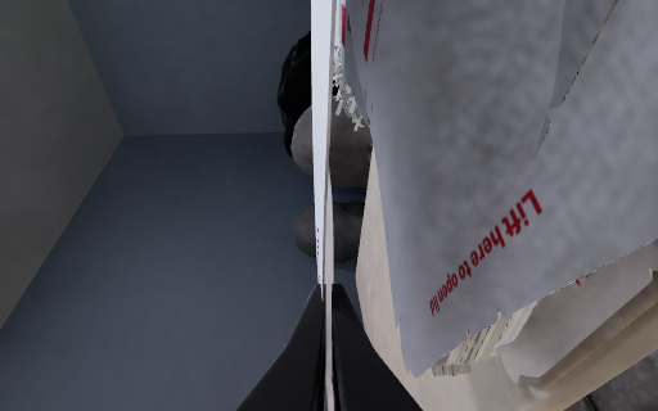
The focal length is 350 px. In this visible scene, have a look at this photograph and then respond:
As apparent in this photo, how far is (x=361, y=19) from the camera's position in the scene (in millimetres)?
468

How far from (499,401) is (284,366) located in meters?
0.343

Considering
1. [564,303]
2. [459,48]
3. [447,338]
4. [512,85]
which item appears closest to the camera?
[512,85]

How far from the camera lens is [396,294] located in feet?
1.033

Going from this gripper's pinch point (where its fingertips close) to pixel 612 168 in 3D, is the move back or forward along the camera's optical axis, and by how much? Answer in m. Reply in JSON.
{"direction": "back", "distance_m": 0.024}

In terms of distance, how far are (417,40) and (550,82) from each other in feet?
0.510

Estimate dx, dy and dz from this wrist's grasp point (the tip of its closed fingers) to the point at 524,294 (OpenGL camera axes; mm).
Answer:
(68, -2, -10)

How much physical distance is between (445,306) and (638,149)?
0.129 metres

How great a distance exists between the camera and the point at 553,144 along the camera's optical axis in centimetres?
10.4

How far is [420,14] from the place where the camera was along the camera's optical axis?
0.761 ft

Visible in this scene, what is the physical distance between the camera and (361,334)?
7.8 cm

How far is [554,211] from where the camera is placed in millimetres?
105

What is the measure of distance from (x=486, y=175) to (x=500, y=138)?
1.7 cm

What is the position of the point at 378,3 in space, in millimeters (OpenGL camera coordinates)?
(53, 218, -373)

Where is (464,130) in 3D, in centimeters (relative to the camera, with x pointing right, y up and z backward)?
(6.3, 3.5, -16.0)

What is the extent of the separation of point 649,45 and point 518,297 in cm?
8.3

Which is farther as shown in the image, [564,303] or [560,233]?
[564,303]

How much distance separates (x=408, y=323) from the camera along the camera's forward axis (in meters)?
0.273

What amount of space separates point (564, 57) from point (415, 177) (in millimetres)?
140

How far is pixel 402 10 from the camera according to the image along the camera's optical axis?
0.913ft

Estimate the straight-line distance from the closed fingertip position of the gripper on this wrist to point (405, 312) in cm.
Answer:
18.9

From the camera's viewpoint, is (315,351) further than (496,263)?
No

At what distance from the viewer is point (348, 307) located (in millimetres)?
90

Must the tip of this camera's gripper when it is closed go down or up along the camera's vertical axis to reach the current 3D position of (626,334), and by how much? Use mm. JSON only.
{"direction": "down", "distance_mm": 47}

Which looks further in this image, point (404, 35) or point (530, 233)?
point (404, 35)

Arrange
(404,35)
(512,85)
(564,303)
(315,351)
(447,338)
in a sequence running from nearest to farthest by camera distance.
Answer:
(315,351) < (512,85) < (447,338) < (564,303) < (404,35)

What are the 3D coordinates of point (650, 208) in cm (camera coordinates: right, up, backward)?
(7.1, -0.1, -7.7)
